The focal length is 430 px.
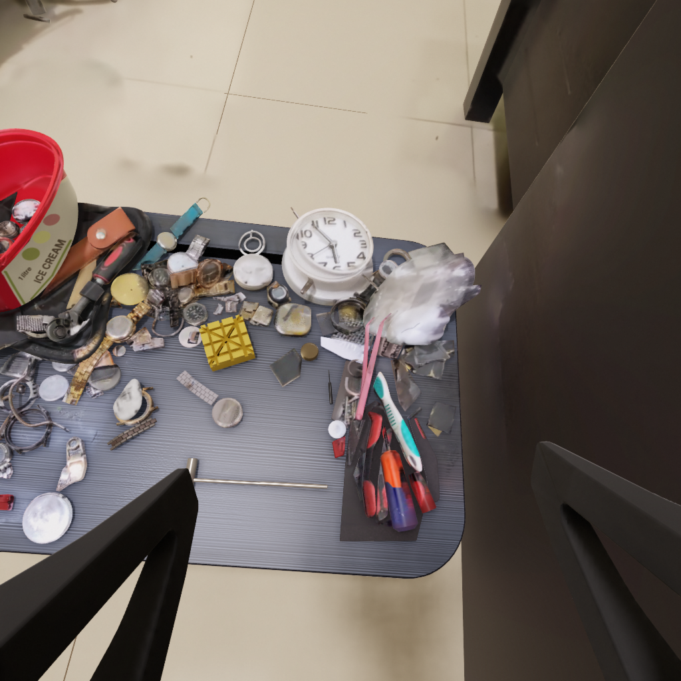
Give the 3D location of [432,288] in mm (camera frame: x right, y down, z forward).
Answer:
(110, -62, 508)

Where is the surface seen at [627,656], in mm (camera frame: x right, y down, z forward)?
(54, 59, 79)

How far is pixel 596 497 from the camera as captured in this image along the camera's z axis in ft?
0.270

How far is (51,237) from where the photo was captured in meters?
0.476

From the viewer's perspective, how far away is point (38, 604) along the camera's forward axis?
0.060 m

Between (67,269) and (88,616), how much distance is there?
0.522 meters

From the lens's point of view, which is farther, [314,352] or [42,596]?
[314,352]

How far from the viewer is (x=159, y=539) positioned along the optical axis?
93 mm

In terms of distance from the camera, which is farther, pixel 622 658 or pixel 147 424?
pixel 147 424

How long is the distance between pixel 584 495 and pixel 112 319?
20.01 inches

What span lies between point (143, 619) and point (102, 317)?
459 mm

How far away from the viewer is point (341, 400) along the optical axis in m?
0.477

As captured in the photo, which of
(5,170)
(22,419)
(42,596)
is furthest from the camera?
(5,170)

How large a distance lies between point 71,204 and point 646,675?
615 mm

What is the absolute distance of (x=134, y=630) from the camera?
0.293ft

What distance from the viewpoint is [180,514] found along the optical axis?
10.4cm

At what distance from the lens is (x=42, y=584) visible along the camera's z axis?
0.065m
